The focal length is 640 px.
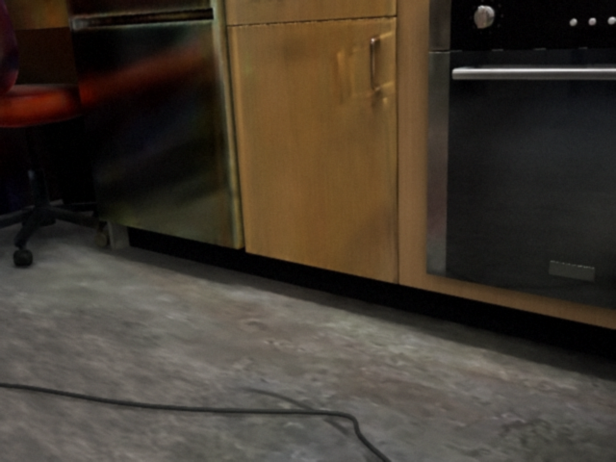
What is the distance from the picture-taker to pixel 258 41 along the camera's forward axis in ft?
4.95

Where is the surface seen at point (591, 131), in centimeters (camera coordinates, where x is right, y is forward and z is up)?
(49.1, 110.8, 17.3)

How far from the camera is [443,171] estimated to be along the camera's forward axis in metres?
1.29

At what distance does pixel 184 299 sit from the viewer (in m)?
1.72

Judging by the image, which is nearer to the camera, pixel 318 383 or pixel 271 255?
pixel 318 383

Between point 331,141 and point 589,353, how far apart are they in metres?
0.71

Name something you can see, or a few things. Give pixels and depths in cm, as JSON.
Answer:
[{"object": "orange chair", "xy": [15, 113], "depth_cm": 190.3}, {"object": "cabinet door", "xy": [342, 209], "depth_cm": 150.0}, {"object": "dishwasher door", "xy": [189, 158], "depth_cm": 172.4}]

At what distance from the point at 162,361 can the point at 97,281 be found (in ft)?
1.89

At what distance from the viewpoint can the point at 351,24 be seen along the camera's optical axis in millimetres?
1353

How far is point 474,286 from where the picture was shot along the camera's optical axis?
1355mm

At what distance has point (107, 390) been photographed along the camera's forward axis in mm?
1297

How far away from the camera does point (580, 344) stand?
1.33 metres

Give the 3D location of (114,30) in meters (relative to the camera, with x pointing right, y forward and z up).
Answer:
(-0.534, 1.760, 0.552)

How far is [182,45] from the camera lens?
1.62 m

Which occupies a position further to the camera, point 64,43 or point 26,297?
point 64,43

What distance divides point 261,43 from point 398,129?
406 millimetres

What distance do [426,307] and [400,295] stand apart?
72mm

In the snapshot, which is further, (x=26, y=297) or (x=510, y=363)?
(x=26, y=297)
